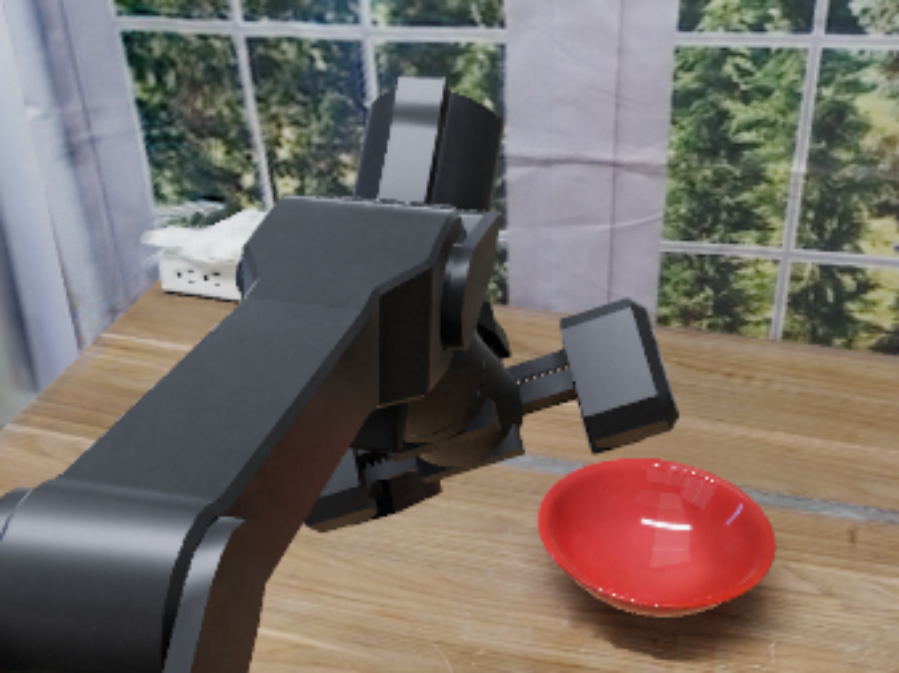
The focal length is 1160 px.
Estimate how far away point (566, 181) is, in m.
1.117
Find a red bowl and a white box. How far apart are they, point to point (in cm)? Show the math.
Red bowl: pixel (666, 557), depth: about 85.7 cm
White box: pixel (213, 279), depth: about 120.4 cm
Gap across the image: about 46.2 cm
Depth gap = 120.4 - 85.7 = 34.7 cm
Straight-line distance = sqrt(gap across the image^2 + depth gap^2) = sqrt(46.2^2 + 34.7^2) = 57.8 cm
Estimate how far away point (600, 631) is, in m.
0.807
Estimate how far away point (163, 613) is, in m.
0.210
